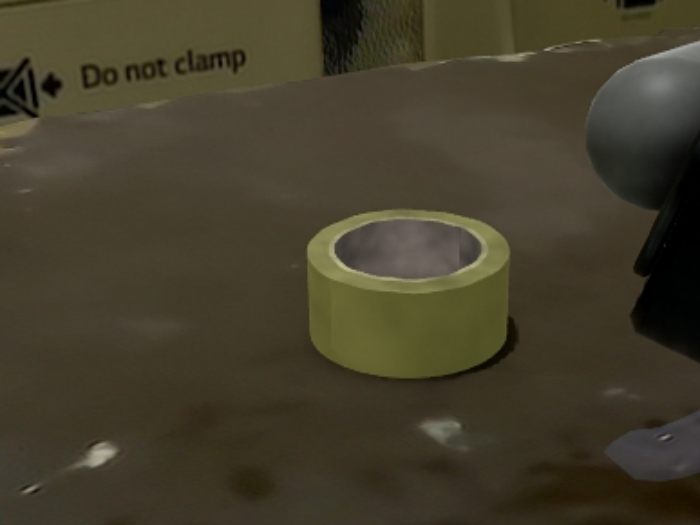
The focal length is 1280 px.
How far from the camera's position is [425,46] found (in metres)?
1.509

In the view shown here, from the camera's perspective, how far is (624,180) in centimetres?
28.7

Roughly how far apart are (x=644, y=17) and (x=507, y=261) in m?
1.086

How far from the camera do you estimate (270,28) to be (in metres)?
1.392

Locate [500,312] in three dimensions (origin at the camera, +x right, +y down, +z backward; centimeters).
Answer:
(7.4, 2.5, -63.3)

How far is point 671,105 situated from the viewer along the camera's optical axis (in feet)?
0.915

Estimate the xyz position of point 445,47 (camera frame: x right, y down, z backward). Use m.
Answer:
(0.114, -0.255, -1.521)

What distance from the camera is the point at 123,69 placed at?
1.341m

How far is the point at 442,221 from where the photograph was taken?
67.6 cm

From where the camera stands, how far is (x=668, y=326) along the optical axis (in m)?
0.276

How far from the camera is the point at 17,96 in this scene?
130.6 centimetres

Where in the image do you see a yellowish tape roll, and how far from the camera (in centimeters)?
(418, 286), 60.5 centimeters
